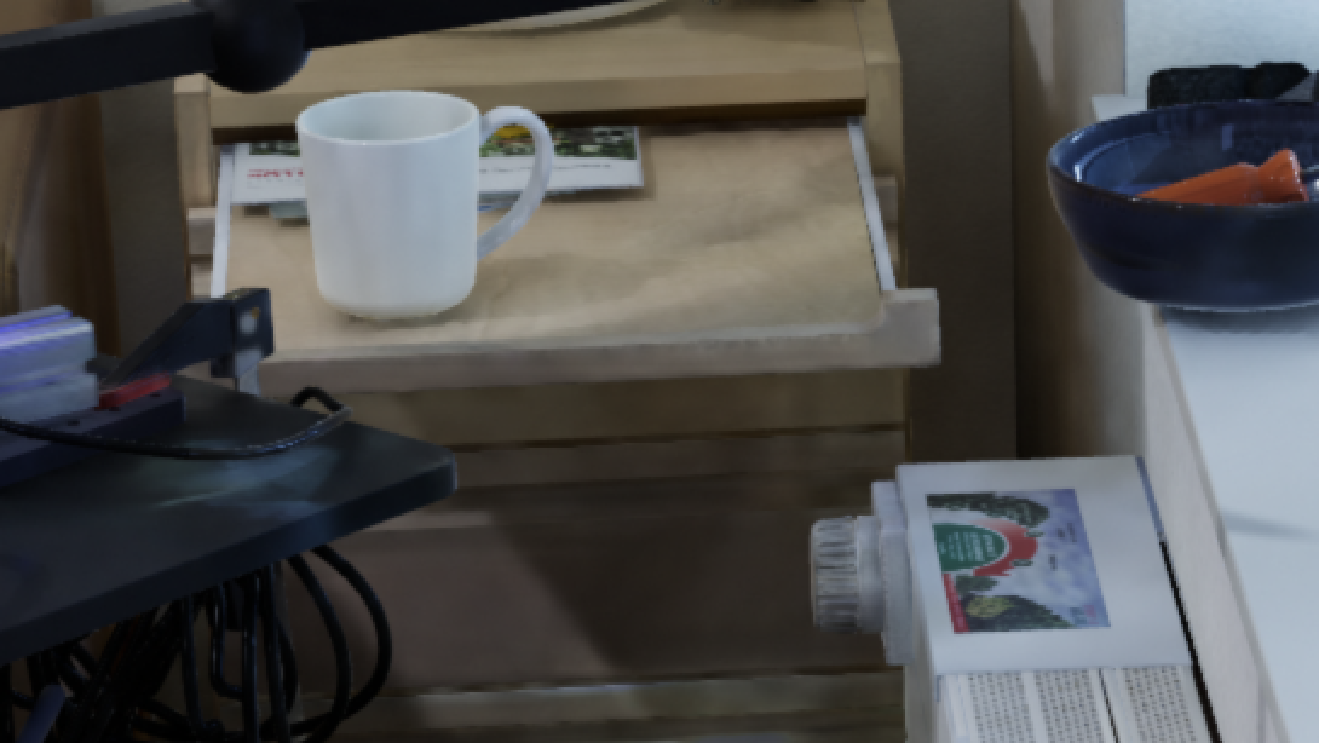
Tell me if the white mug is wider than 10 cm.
yes
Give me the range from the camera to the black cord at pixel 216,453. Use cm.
336 cm
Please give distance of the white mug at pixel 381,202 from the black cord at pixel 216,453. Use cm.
38 cm
